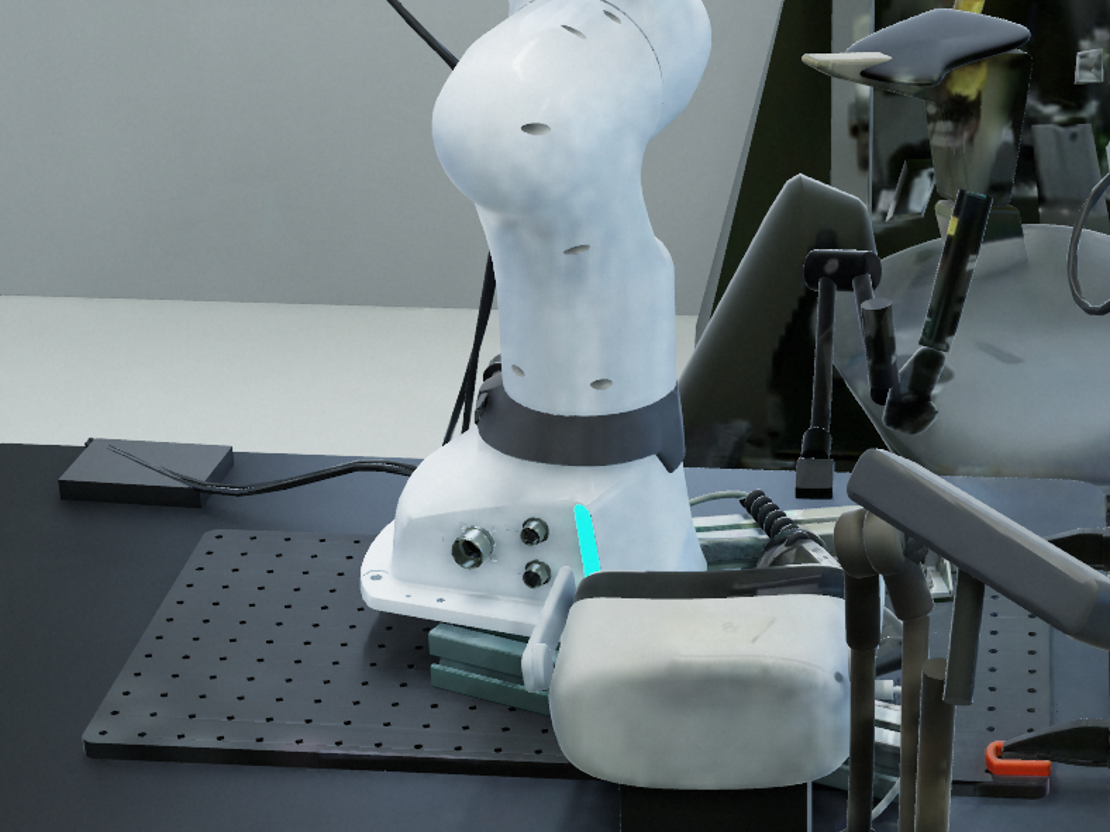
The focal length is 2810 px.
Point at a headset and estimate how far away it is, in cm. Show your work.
Position in the image: (740, 637)
Edges: (685, 571), (686, 789)
Span in pixels = √((686 − 685)² + (789 − 571)²) = 218 px
True span ≈ 12.5 cm
Depth = focal length × true span / span in pixels = 2810 × 12.5 / 218 = 161.1 cm
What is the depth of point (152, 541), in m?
2.02
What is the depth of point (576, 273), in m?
1.68
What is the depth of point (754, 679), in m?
1.55
